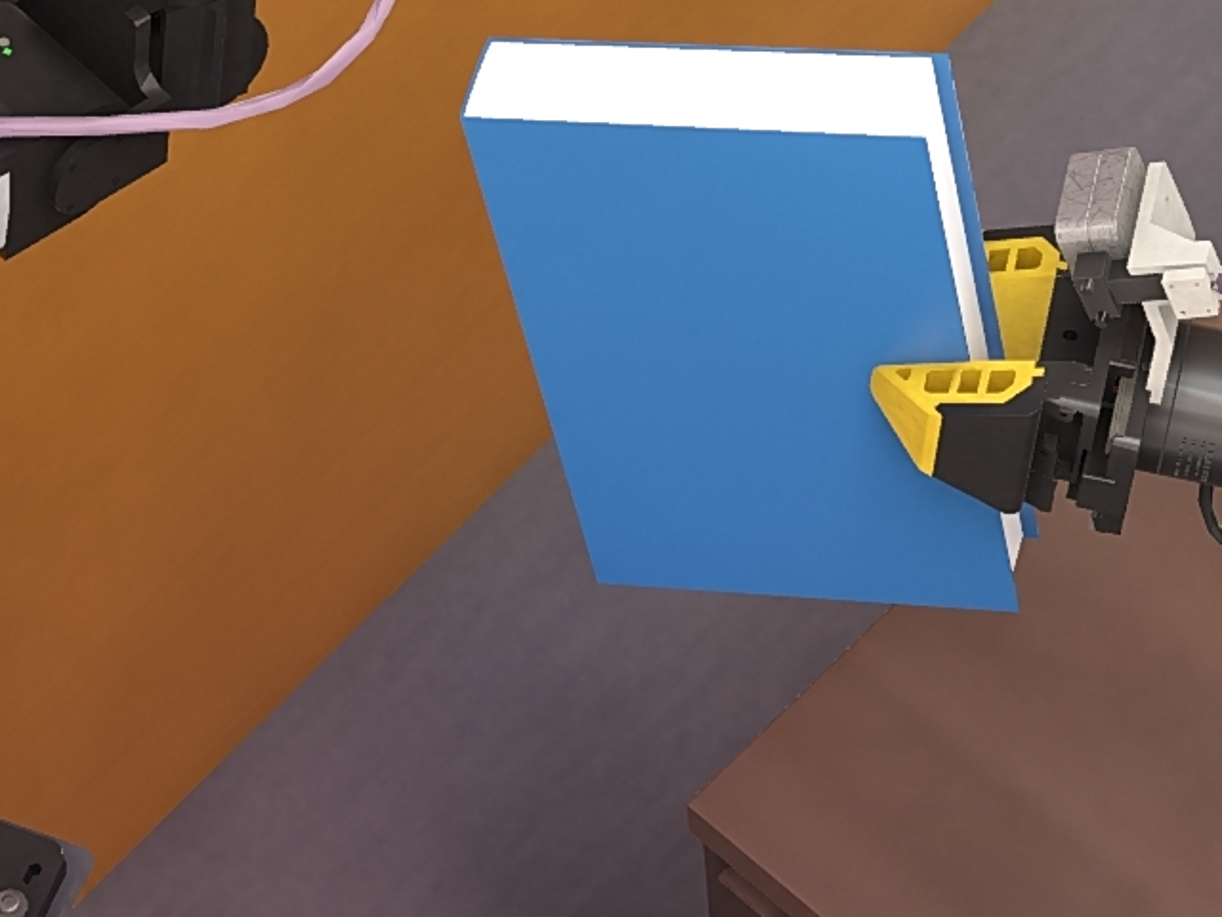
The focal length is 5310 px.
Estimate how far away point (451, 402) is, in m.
2.89
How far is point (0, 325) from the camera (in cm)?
244.7
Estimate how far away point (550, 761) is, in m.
2.92
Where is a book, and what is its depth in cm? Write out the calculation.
Pixel: (760, 193)
Endpoints: (534, 366), (990, 280)
Span in the image = sqrt((990 - 534)^2 + (366 - 280)^2) = 464 px
Actual span ≈ 17.0 cm
Depth = focal length * actual span / span in the image = 5310 * 17.0 / 464 = 194.5 cm
